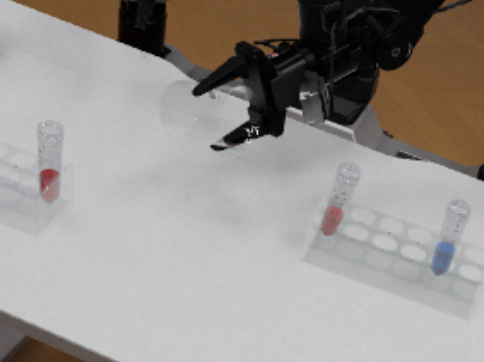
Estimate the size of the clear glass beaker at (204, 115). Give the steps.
Physical span ≈ 12.3 cm
Endpoints: (159, 111), (261, 120)
Span in the image = sqrt((261 - 159)^2 + (120 - 111)^2) = 102 px
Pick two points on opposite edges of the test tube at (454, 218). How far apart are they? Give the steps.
Physical span ≈ 6.6 cm
Endpoints: (442, 250), (462, 200)
Span in the image = sqrt((462 - 442)^2 + (250 - 200)^2) = 54 px
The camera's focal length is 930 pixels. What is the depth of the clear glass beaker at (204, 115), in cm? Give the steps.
Distance from the camera = focal length * physical span / span in the image = 930 * 12.3 / 102 = 112.1 cm
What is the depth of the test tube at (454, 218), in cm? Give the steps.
Distance from the camera = focal length * physical span / span in the image = 930 * 6.6 / 54 = 113.7 cm
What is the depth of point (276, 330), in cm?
108.0
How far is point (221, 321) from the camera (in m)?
1.074
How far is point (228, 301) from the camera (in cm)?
110.0
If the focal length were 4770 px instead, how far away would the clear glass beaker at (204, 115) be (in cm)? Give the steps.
Distance from the camera = focal length * physical span / span in the image = 4770 * 12.3 / 102 = 575.2 cm
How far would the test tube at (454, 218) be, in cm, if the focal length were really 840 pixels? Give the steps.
Distance from the camera = focal length * physical span / span in the image = 840 * 6.6 / 54 = 102.7 cm
